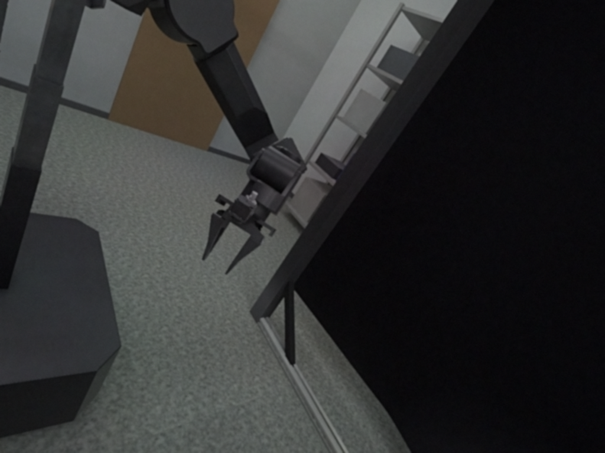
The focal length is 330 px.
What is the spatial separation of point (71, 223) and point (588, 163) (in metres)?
1.609

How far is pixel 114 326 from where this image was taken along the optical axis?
0.893 meters

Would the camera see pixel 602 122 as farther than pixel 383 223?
No

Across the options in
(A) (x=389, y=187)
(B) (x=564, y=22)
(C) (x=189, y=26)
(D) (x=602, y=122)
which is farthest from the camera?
(A) (x=389, y=187)

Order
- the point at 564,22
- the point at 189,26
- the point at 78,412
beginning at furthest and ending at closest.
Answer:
the point at 564,22
the point at 78,412
the point at 189,26

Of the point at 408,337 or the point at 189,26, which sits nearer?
the point at 189,26

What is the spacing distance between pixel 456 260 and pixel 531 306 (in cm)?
25.2

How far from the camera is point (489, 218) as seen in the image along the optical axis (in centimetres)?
109.0

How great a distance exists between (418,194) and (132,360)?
3.897 ft

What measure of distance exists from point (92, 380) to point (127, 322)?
1.433 feet

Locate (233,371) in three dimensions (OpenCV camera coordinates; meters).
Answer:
(-0.267, 0.566, 1.281)

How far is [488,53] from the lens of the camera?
3.727ft

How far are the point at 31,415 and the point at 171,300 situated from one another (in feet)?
2.172

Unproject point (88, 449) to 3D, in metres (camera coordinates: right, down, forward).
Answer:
(-0.550, 0.573, 0.847)

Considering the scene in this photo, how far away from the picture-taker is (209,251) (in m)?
0.517

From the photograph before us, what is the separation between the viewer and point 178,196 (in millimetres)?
2173

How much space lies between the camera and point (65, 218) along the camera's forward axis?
3.674 feet

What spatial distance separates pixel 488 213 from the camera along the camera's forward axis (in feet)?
3.587

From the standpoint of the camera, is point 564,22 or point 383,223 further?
point 383,223

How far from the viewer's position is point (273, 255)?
2210 millimetres

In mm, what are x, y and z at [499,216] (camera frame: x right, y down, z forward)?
(640, -32, 1071)

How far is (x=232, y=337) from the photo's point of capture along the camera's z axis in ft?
4.673

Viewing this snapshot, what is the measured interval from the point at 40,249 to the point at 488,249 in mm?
1388
